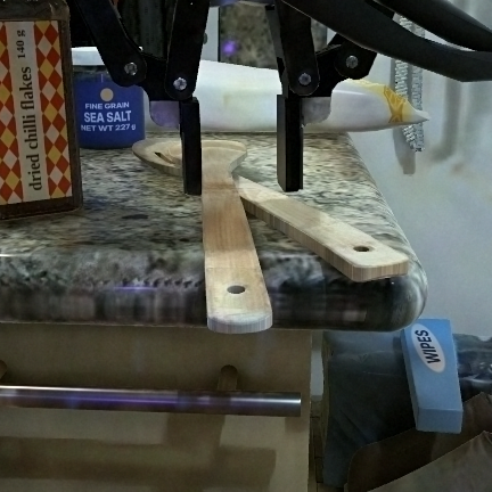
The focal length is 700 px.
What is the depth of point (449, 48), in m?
0.115
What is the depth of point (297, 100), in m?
0.272
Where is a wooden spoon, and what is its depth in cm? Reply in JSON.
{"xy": [238, 308], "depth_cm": 26.6}
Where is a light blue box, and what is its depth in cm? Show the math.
Position in the image: (432, 380)
Opposite edges: (407, 380), (457, 373)
Apparent span = √((457 - 407)² + (380 - 373)²) = 50 px
Physical span ≈ 4.6 cm
Distance = focal length · physical span / apparent span = 700 · 4.6 / 50 = 64.4 cm
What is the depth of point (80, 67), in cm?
57.7
